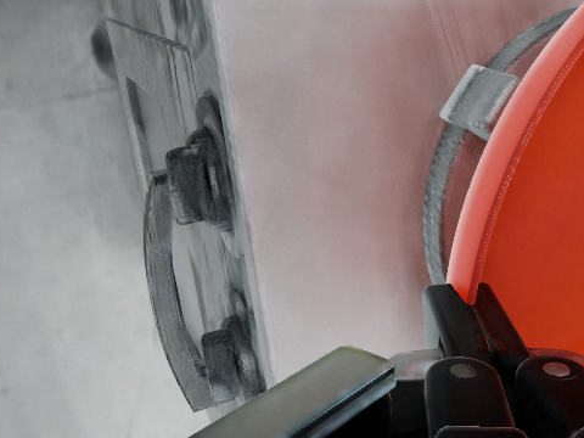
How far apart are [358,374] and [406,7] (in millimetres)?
143

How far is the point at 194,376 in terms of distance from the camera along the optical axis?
0.354m

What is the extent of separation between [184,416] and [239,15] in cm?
59.8

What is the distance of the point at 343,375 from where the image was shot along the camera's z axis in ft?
0.374

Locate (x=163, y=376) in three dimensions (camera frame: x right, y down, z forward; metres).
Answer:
(-0.122, 0.149, 0.728)

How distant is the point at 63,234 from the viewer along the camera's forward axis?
65.9cm

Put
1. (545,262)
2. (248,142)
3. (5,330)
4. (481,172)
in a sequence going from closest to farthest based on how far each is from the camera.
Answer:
(481,172)
(545,262)
(248,142)
(5,330)

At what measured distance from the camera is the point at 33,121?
2.051 feet

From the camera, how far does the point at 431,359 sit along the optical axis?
5.36 inches

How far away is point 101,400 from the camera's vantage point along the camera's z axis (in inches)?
28.12

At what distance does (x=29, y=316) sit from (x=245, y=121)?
0.512m

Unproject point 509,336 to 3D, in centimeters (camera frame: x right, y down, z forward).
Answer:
(3.9, 2.1, 13.7)

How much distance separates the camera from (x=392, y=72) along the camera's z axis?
230 millimetres

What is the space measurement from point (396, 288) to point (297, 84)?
77 millimetres

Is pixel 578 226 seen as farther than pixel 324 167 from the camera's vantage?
No

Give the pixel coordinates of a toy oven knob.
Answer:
(191, 181)

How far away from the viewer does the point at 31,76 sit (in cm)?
61.5

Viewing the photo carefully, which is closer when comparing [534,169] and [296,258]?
[534,169]
